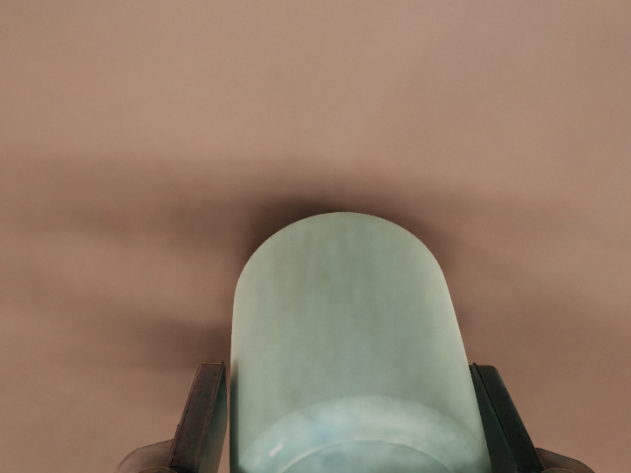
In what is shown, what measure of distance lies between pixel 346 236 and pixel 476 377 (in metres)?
0.053

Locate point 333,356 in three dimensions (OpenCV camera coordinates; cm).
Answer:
(0.4, 2.6, 11.4)

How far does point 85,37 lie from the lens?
0.167m

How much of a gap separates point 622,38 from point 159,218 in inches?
6.55

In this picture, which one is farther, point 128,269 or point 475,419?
point 128,269

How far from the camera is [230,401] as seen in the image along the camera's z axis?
5.33 inches

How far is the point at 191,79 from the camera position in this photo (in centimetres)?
17.2

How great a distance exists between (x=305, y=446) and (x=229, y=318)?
0.106m

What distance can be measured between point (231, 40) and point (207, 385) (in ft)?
0.349

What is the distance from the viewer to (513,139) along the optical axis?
0.590 ft

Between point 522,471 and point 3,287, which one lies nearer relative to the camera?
point 522,471

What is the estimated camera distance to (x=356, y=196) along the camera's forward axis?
0.613ft

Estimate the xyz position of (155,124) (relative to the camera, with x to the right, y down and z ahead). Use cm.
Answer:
(-5.4, -3.8, 17.7)

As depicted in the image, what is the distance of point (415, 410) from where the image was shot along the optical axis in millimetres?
104

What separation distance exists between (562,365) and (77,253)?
0.194 m

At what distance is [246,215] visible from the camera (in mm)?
189

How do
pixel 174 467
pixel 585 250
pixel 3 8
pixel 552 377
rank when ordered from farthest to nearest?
pixel 552 377
pixel 585 250
pixel 3 8
pixel 174 467

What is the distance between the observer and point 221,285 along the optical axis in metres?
0.199

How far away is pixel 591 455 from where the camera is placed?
0.757 ft

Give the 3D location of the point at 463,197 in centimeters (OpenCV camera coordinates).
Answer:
(5.3, -1.4, 18.7)

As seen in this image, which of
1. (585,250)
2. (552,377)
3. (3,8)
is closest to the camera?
(3,8)

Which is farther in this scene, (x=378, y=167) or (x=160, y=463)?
(x=378, y=167)

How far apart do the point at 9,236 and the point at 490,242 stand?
17.6 centimetres
